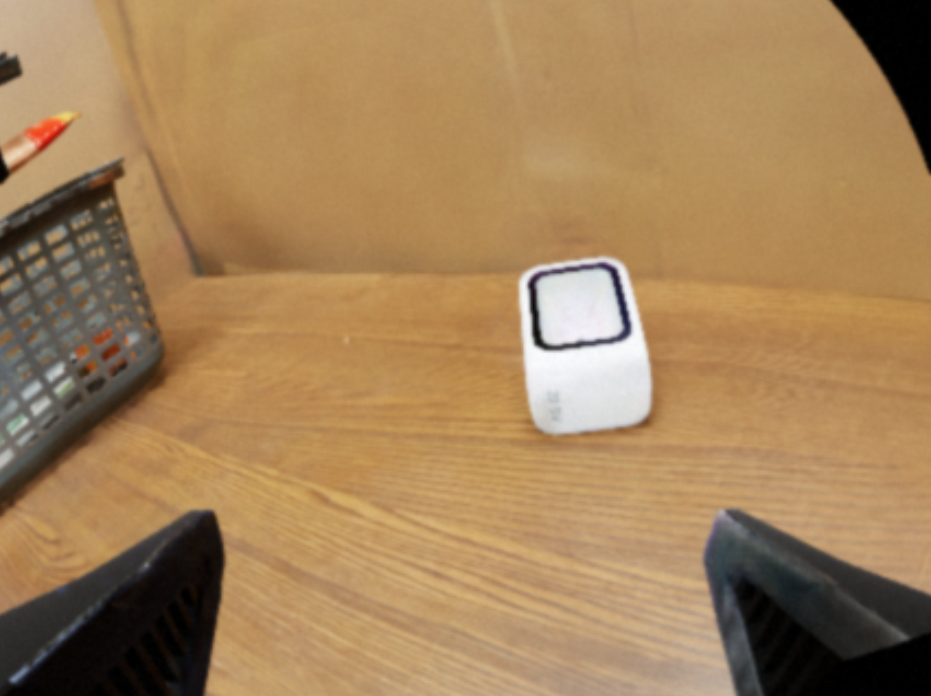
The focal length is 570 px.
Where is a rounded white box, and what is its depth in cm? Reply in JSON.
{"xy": [605, 353], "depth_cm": 39.1}
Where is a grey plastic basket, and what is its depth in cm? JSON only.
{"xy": [29, 217], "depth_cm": 46.9}
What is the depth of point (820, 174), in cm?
42.8
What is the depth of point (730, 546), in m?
0.10
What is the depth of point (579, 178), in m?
0.56
